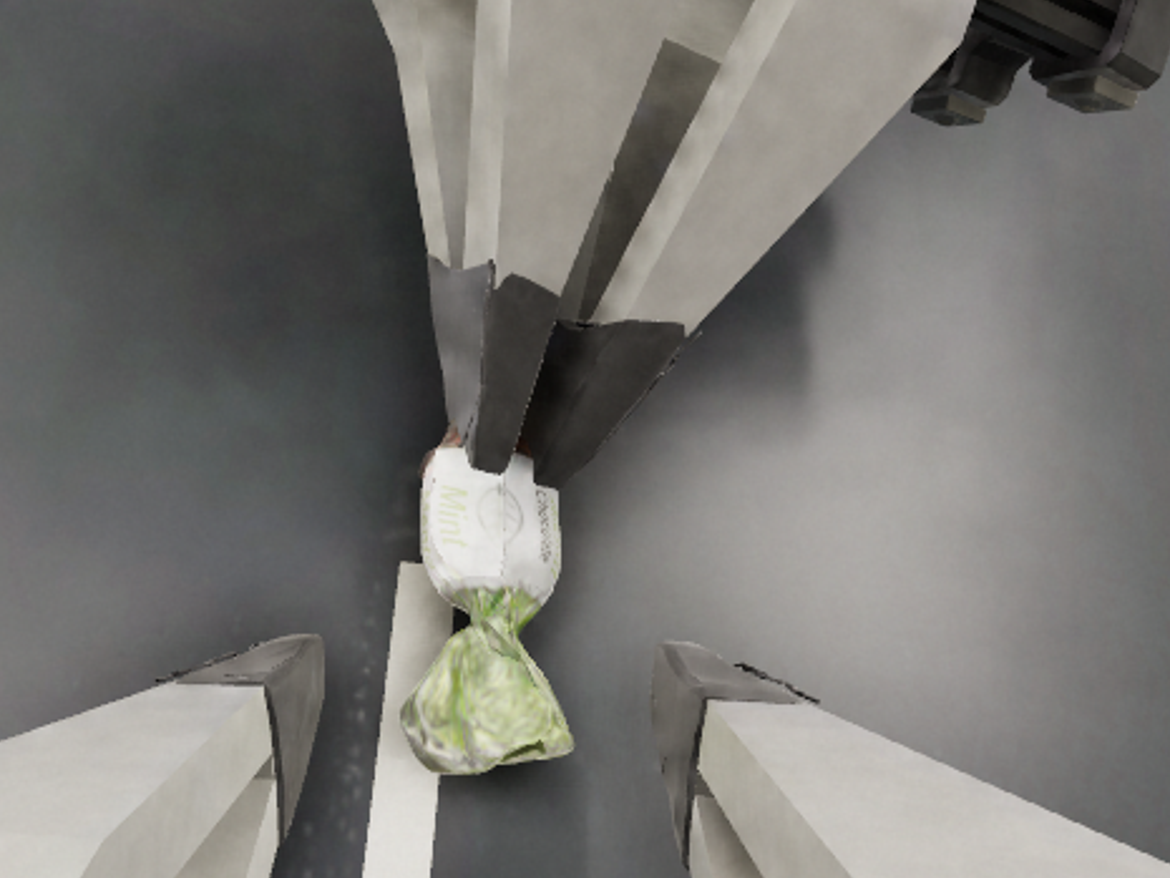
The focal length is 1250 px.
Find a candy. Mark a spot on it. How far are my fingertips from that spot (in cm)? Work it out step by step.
Where the fingertips would meet: at (487, 659), depth ≈ 16.3 cm
Candy: at (476, 693), depth ≈ 16.5 cm
Ahead = object depth − fingertip depth = 16.5 − 16.3 = 0.2 cm
Right of the fingertips ≈ -0.1 cm
Down from the fingertips ≈ 0.5 cm
Straight-line distance = √(ahead² + right² + down²) = √(0.2² + (-0.1)² + 0.5²) = 0.5 cm
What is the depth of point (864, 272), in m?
0.225
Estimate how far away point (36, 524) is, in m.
0.171
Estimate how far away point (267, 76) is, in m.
0.216
